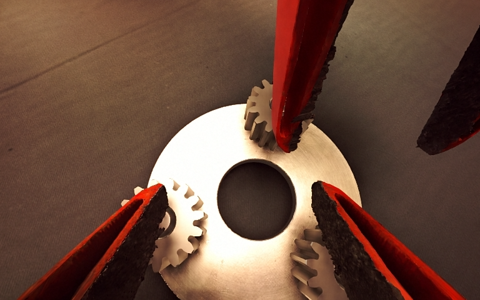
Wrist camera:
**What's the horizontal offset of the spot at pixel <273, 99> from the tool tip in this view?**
Right: 1.4 centimetres.

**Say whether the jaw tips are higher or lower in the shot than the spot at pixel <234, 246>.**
Higher.

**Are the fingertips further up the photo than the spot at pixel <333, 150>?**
No.

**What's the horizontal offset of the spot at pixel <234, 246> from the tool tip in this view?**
Left: 0.3 centimetres.

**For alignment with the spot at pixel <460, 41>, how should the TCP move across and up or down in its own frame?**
Right: 22.3 centimetres, up: 5.9 centimetres.

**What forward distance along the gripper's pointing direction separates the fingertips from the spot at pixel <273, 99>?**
1.2 centimetres.

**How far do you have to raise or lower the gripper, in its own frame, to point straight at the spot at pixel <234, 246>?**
Down: 4.6 centimetres.

